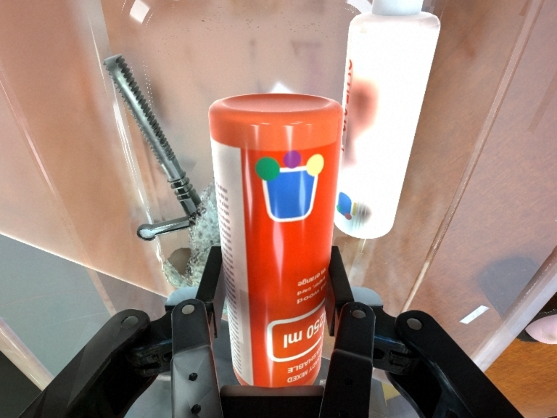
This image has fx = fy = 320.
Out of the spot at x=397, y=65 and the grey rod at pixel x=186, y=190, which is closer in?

The spot at x=397, y=65.

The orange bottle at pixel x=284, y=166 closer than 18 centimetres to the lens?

Yes.

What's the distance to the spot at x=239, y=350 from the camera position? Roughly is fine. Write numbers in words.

Fifteen centimetres.

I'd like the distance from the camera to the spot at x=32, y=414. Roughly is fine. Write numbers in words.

Eight centimetres.

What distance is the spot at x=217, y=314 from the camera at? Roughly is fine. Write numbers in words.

Thirteen centimetres.

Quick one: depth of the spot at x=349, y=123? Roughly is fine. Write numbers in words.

Twenty centimetres.

